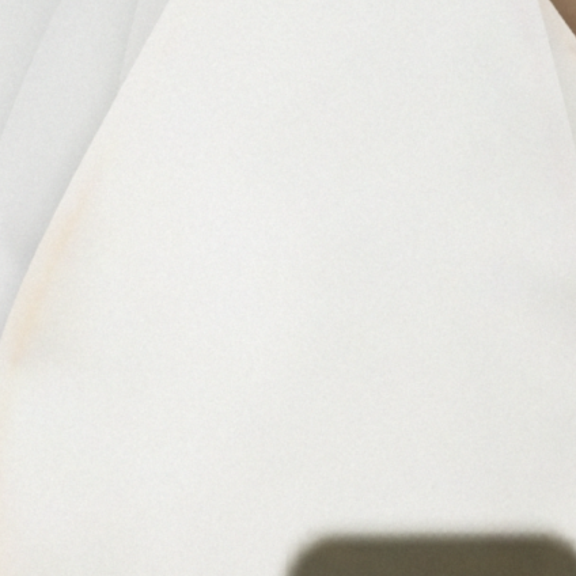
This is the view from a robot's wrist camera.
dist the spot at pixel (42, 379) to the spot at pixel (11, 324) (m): 0.01
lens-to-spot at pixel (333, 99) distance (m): 0.11
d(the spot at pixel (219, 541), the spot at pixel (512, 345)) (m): 0.05
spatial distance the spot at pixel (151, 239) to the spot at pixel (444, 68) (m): 0.05
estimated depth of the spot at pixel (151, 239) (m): 0.10
